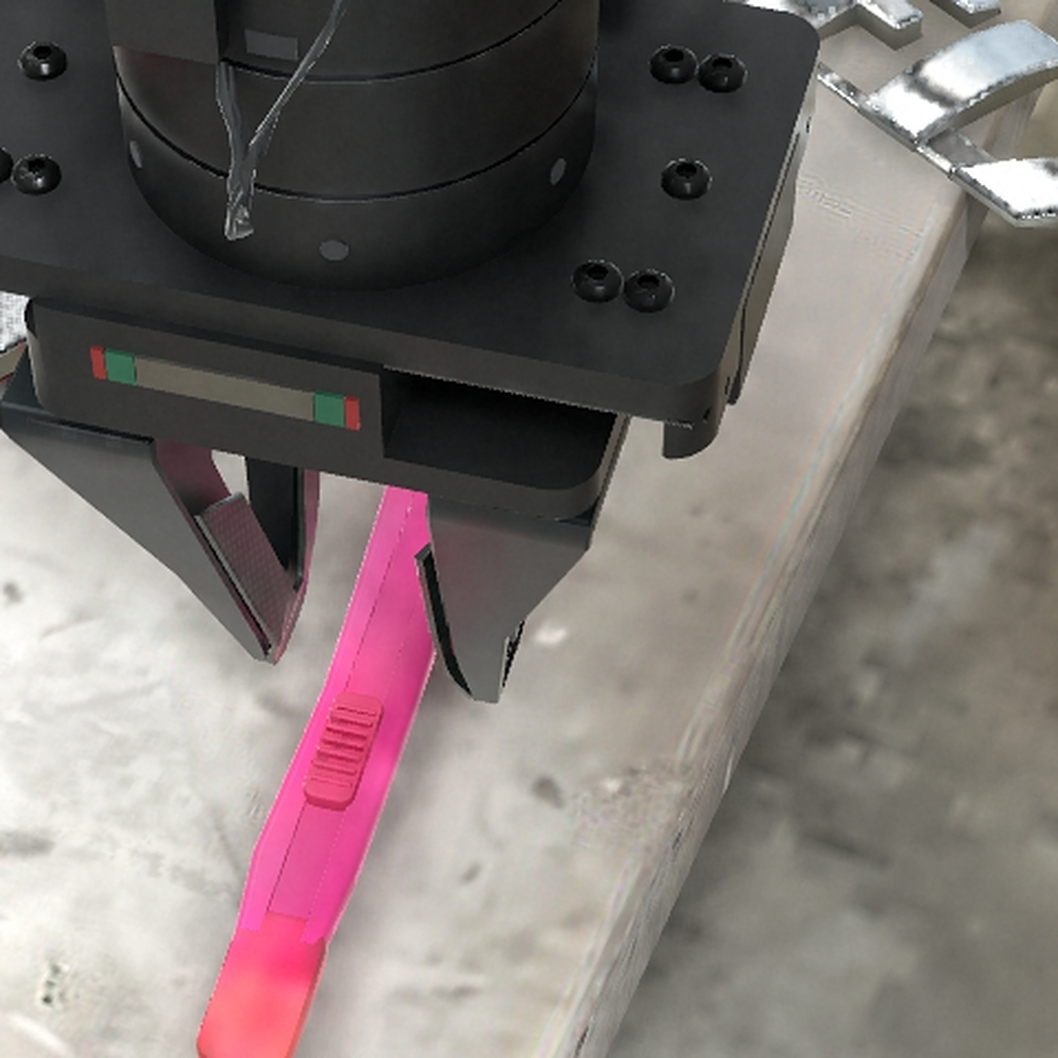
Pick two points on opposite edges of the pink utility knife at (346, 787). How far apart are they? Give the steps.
True span ≈ 1.5 cm
Edges: (288, 767), (385, 801)
Span in pixels = √((385 − 288)² + (801 − 767)²) = 103 px
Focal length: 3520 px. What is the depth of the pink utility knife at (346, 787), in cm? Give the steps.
Depth = focal length × true span ÷ span in pixels = 3520 × 1.5 ÷ 103 = 51.3 cm
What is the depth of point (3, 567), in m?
0.54
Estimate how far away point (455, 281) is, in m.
0.41
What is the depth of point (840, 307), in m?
0.57
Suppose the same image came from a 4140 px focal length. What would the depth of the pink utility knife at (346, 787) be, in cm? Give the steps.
Depth = focal length × true span ÷ span in pixels = 4140 × 1.5 ÷ 103 = 60.3 cm
